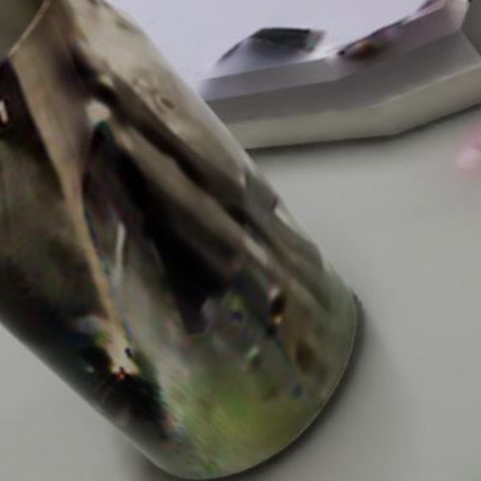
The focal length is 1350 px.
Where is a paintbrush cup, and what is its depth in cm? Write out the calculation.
Location: (133, 173)
Edge pixels: (6, 329), (218, 118)
Span in pixels = sqrt((218 - 6)**2 + (329 - 118)**2) = 299 px
Physical span ~ 6.5 cm
Depth = focal length * physical span / span in pixels = 1350 * 6.5 / 299 = 29.3 cm
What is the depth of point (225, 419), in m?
0.295
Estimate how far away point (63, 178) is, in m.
0.267
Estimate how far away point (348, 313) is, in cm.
31.3
